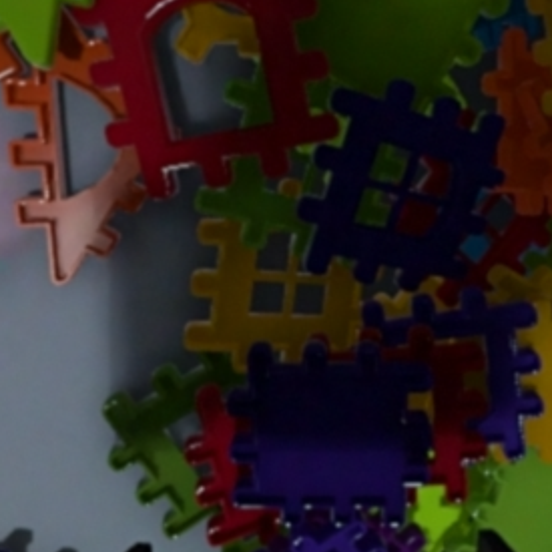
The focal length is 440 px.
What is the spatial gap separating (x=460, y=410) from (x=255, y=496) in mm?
63

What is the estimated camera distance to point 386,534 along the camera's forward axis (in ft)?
0.49

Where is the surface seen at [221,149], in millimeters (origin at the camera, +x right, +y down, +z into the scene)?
(-11, -31, 100)

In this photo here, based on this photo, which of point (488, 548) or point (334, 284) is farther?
point (334, 284)

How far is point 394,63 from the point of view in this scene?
0.10 meters

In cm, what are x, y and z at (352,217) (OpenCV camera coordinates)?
(2.1, -1.7, 11.1)

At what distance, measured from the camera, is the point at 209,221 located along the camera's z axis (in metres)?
0.12

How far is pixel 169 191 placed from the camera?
10.6cm

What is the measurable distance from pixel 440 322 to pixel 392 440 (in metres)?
0.04

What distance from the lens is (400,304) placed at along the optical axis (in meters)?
0.14

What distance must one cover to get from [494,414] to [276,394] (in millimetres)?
66

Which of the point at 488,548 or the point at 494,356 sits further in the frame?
the point at 494,356

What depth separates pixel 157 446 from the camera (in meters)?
0.14

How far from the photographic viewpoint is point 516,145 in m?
0.12

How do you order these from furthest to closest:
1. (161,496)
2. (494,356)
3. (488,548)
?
(161,496) > (494,356) > (488,548)

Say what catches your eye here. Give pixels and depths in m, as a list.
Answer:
- plain dark blue tile (320, 436): 0.130 m
- lime triangular tile (15, 9): 0.088 m

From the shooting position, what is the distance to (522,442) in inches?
5.14
